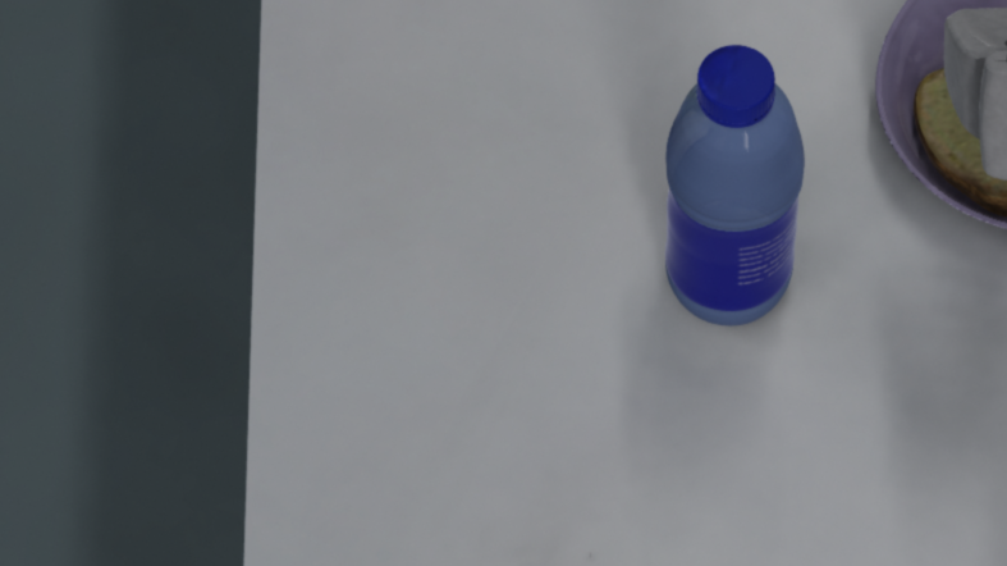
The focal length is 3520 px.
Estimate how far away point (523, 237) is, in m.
2.001
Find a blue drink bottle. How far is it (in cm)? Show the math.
Location: (745, 263)
Opposite edges: (666, 204), (798, 204)
Apparent span = 798 - 666 = 132 px
True span ≈ 7.1 cm
Depth = focal length * true span / apparent span = 3520 * 7.1 / 132 = 189.3 cm
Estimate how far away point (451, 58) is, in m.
2.060
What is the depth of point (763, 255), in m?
1.906
